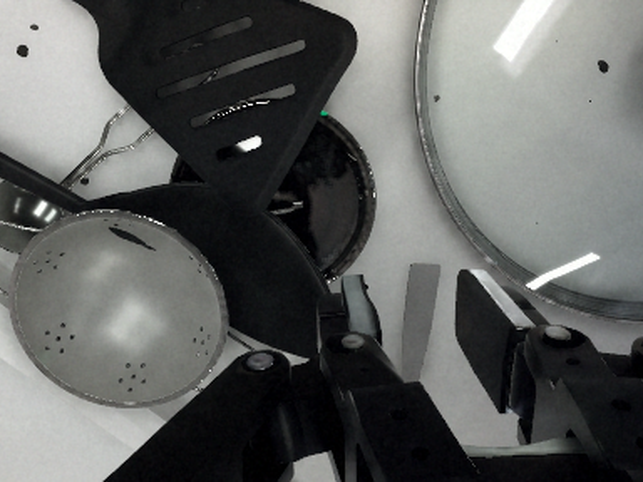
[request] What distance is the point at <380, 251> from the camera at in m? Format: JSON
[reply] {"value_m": 0.294}
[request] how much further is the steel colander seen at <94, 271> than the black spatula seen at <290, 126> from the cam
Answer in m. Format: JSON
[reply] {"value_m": 0.059}
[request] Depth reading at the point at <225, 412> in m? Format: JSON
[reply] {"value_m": 0.097}
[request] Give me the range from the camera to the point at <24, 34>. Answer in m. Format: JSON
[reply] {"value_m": 0.254}
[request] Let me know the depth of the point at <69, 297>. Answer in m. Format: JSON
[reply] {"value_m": 0.279}
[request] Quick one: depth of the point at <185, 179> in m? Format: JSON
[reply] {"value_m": 0.273}
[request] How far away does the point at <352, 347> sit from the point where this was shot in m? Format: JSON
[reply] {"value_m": 0.115}
